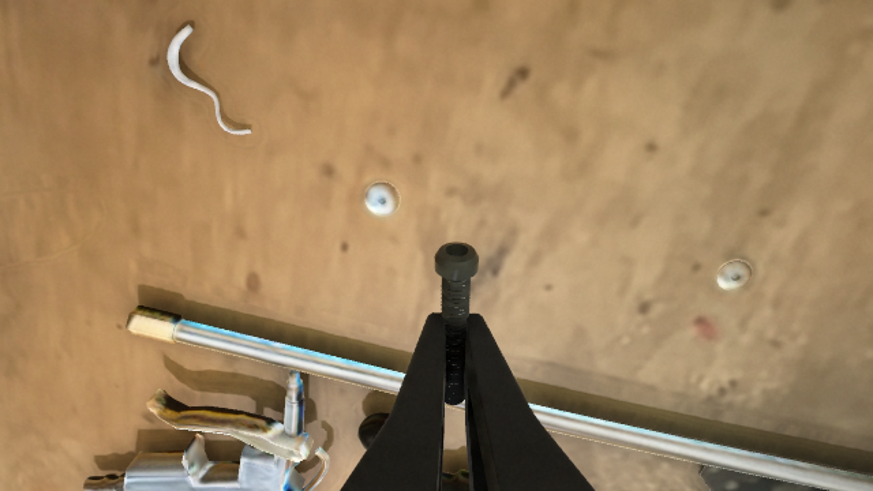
[request] What direction, left or right, puts the gripper in line with the long metal rod at pixel 727,457? Tell me briefly.
[reply] Easy: right.
[request] Should the TCP slide left or right to align with the silver air blow gun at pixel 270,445? Answer in a sentence.
[reply] The answer is left.
[request] How far away along the pointing direction is the silver air blow gun from the gripper fingertips? Answer in a sentence.
[reply] The silver air blow gun is 4cm ahead.
[request] Along the approach direction, how far must the gripper still advance to reach the long metal rod at pixel 727,457? Tell me briefly.
[reply] Roughly 3cm.
